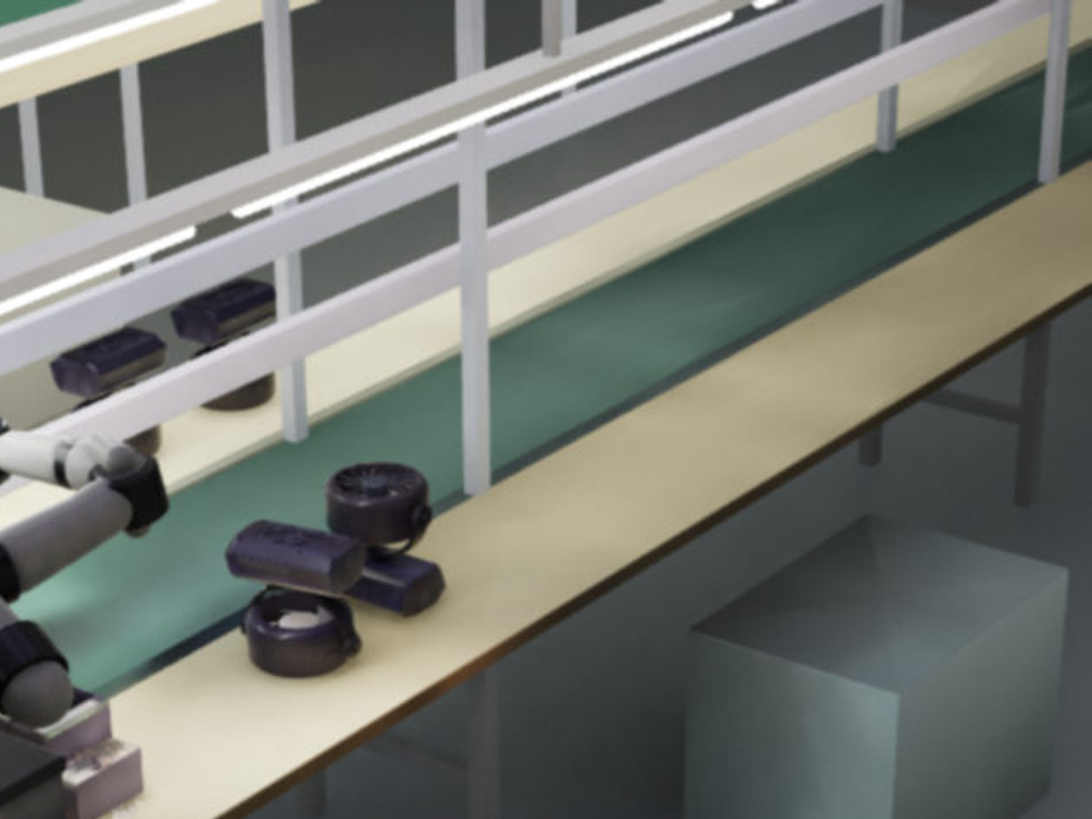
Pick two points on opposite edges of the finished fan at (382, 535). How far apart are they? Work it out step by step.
Physical size ≈ 24.3 cm
Edge pixels: (370, 462), (396, 613)
Size in pixels = √((396 - 370)² + (613 - 462)²) = 153 px
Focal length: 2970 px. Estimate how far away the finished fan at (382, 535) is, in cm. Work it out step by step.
Depth = focal length · physical size / size in pixels = 2970 · 24.3 / 153 = 471.7 cm
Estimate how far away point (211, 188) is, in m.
3.94
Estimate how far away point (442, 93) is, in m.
4.32
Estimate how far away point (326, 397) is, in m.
5.30
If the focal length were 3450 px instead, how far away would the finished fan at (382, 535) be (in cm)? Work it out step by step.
Depth = focal length · physical size / size in pixels = 3450 · 24.3 / 153 = 547.9 cm
